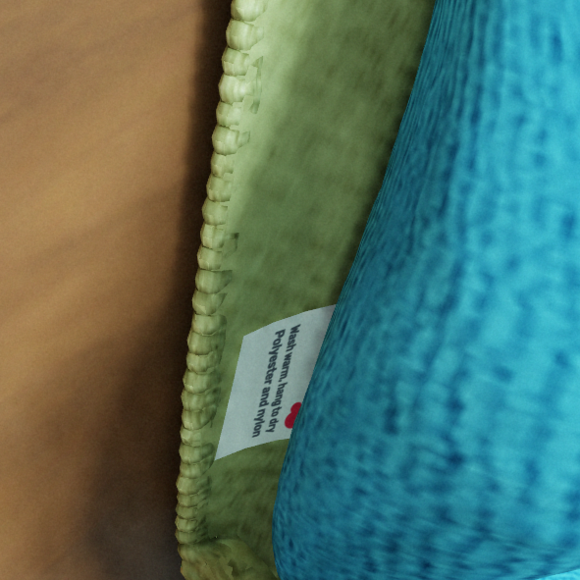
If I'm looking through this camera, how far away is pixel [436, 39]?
Roughly 10.0cm from the viewpoint.

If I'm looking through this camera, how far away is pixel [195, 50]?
Roughly 11.6cm from the viewpoint.

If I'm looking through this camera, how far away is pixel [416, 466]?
Roughly 8.6cm from the viewpoint.

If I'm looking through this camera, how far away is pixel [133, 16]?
Roughly 10.8cm from the viewpoint.

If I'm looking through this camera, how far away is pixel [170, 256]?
Roughly 12.5cm from the viewpoint.

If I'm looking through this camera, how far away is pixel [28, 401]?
Roughly 11.6cm from the viewpoint.

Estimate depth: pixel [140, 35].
10.9cm from the camera.

